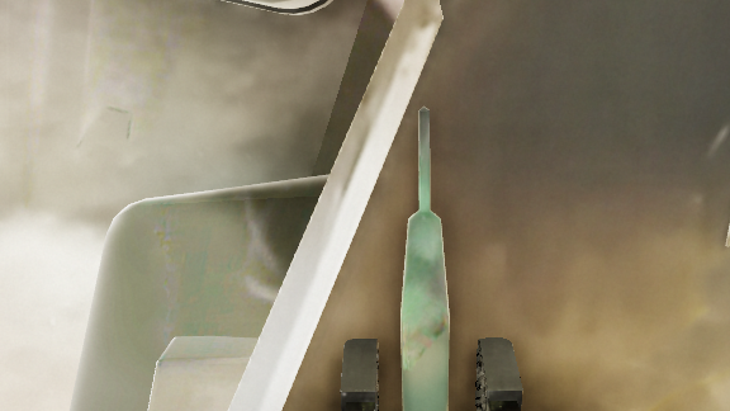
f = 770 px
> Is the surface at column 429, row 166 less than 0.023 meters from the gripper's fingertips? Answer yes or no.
No.
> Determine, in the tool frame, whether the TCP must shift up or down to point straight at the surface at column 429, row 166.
Up.
